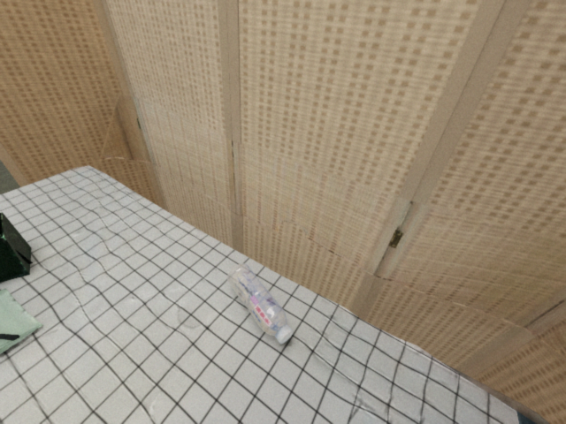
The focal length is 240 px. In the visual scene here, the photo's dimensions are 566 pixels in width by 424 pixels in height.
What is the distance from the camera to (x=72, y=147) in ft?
3.34

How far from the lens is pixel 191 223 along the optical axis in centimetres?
124.2

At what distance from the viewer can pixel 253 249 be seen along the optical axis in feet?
3.20

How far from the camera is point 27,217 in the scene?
0.68m

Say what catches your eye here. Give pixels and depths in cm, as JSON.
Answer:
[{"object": "clear bottle", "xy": [248, 282], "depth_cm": 50.4}]

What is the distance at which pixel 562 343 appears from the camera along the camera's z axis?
609mm

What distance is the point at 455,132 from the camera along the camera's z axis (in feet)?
1.49

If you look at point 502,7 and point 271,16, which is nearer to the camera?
point 502,7

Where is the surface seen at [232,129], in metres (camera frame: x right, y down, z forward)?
(-0.147, -0.240, 0.697)

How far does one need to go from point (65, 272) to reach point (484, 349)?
4.021 ft

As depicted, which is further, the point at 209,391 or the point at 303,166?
the point at 303,166

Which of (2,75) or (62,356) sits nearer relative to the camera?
(62,356)

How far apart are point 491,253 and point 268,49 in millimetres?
708

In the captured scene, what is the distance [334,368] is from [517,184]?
50.6 centimetres

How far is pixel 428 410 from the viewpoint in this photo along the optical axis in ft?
1.31

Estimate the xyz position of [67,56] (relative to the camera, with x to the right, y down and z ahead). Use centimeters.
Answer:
(-77.2, -55.6, 86.3)

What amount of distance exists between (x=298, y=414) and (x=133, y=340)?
0.32 metres

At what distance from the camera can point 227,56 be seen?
22.97 inches
